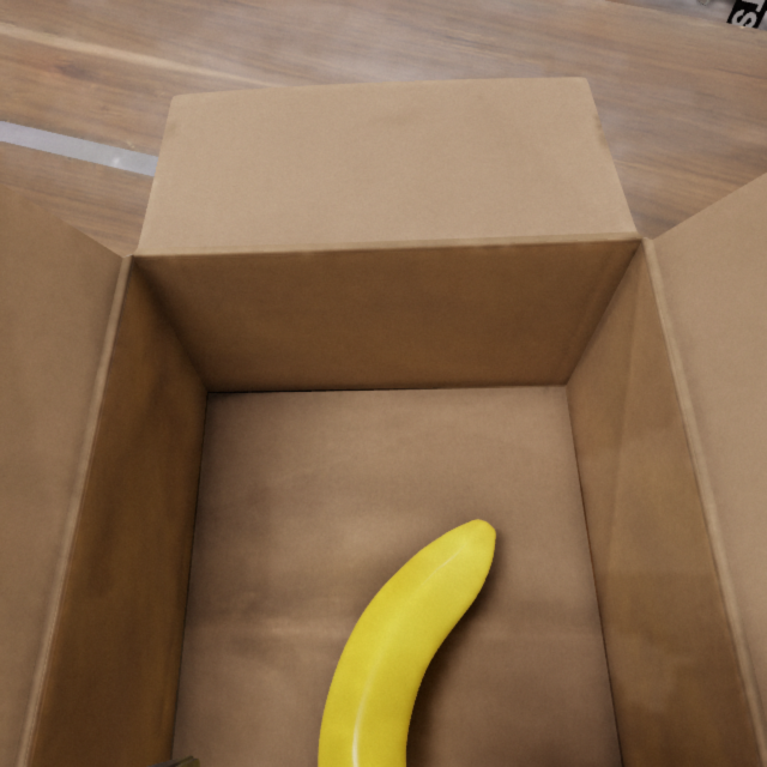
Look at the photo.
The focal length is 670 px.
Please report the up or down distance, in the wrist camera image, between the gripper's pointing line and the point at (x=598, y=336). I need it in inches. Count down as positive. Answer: -1.9
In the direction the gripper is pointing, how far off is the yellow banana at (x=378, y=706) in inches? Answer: 4.4
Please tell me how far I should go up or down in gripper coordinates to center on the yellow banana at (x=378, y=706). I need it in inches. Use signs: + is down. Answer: 3.4
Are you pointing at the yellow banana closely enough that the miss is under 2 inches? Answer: Nope.
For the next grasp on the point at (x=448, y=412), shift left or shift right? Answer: right
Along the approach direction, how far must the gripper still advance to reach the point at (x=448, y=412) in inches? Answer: 9.5
